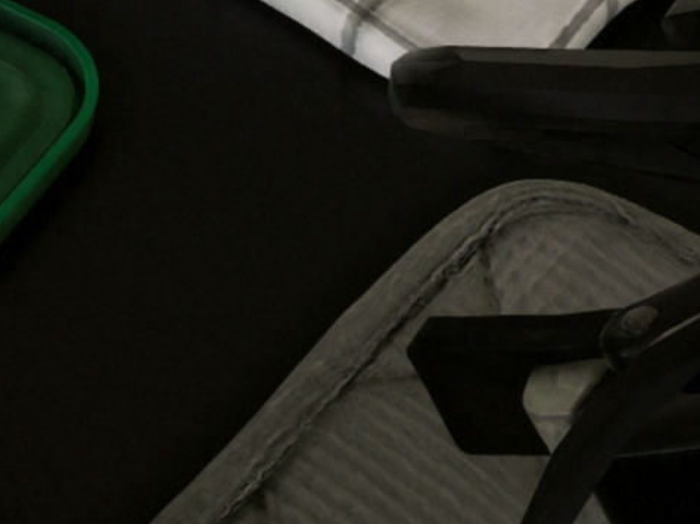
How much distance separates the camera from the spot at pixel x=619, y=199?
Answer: Around 41.3 cm.
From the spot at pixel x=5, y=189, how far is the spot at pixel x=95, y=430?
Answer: Around 5.8 cm.
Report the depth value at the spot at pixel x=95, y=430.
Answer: Around 37.7 cm.
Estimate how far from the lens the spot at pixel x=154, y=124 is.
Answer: Around 42.6 cm.
